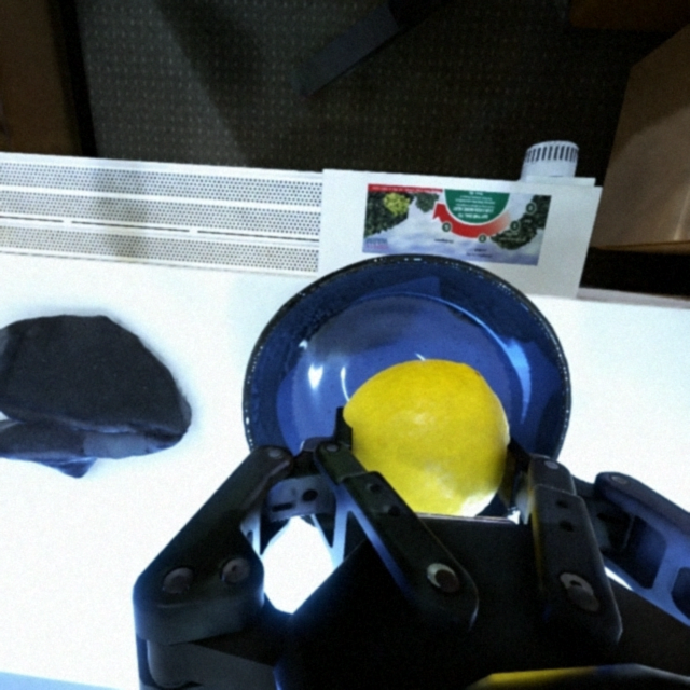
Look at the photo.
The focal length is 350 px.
estimated depth of the dark cloth at column 52, row 368	24.9 cm
farther of the spot at pixel column 518, row 554 and the spot at pixel column 478, row 304	the spot at pixel column 478, row 304
viewer distance to the spot at pixel column 352, row 68	83.5 cm
the spot at pixel column 478, row 304 to the dark cloth at column 52, row 368 straight line	29.7 cm
more distant: the spot at pixel column 115, row 173 or the spot at pixel column 441, row 505	the spot at pixel column 115, row 173
farther target (the spot at pixel column 220, row 436, the spot at pixel column 511, row 13)	the spot at pixel column 511, row 13
